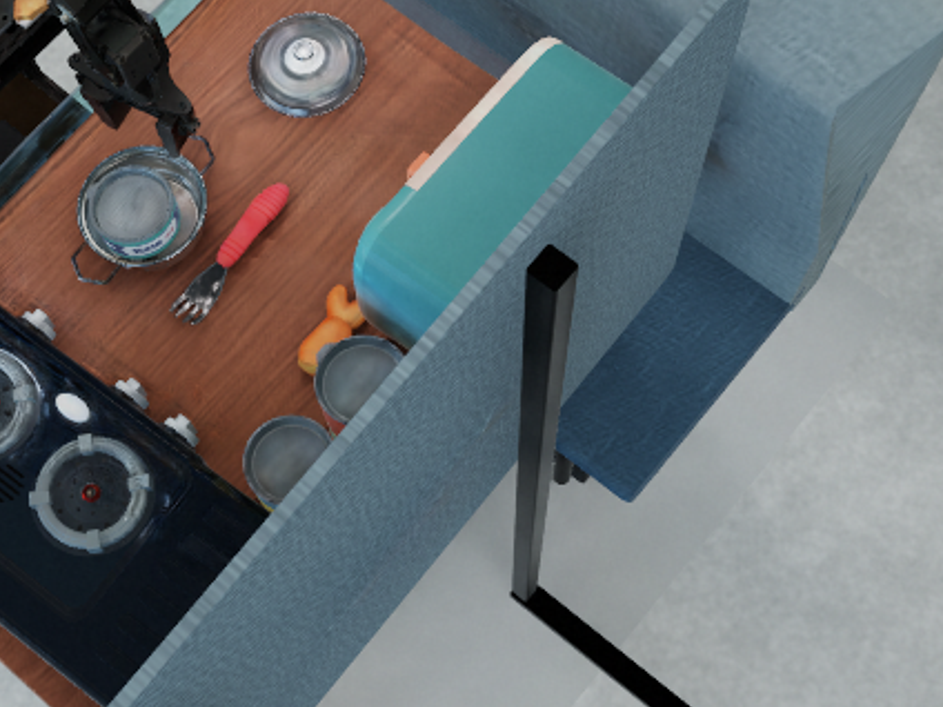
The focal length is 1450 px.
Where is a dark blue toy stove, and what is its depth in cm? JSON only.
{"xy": [130, 501], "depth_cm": 102.8}
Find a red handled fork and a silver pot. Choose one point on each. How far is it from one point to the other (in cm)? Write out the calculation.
Red handled fork: at (207, 285), depth ≈ 111.3 cm
Silver pot: at (174, 172), depth ≈ 114.2 cm
Offset in the image plane ≈ 9.7 cm
Depth offset = 114.2 - 111.3 = 2.9 cm
Total distance = √(offset in the image plane² + depth offset²) = √(9.7² + 2.9²) = 10.1 cm
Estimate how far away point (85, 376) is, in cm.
106.0
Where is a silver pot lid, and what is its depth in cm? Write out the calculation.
Location: (299, 72)
Edges: (247, 65), (364, 65)
Span in the image = 364 - 247 = 117 px
Real span ≈ 9.4 cm
Depth = focal length · real span / span in the image = 1450 · 9.4 / 117 = 116.5 cm
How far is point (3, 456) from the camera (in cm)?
104.8
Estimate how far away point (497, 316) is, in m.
0.82
